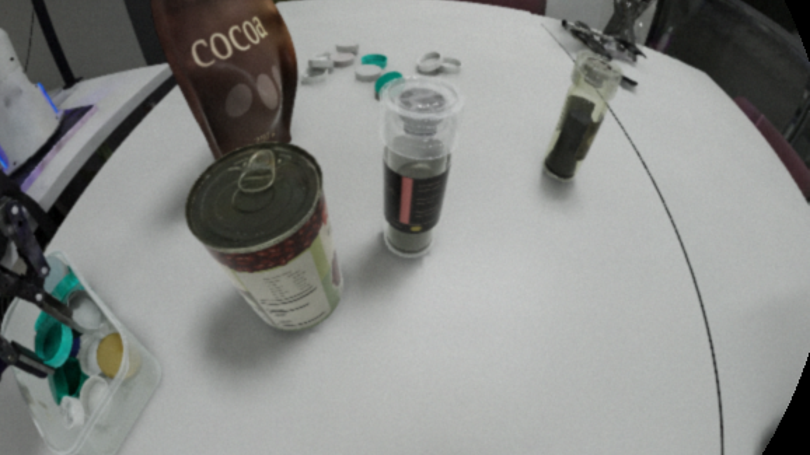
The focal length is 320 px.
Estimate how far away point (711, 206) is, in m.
0.259
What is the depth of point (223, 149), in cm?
29.5
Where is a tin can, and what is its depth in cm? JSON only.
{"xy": [261, 238], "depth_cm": 14.2}
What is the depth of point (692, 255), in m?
0.221
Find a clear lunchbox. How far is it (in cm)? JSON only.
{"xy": [105, 438], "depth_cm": 13.5}
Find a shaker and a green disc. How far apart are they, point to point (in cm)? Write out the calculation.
Shaker: pixel (418, 137), depth ~ 16.0 cm
Green disc: pixel (59, 340), depth ~ 15.8 cm
Gap across the image ~ 29.7 cm
Depth gap = 16.0 - 15.8 = 0.2 cm
Total distance = sqrt(gap across the image**2 + depth gap**2) = sqrt(29.7**2 + 0.2**2) = 29.7 cm
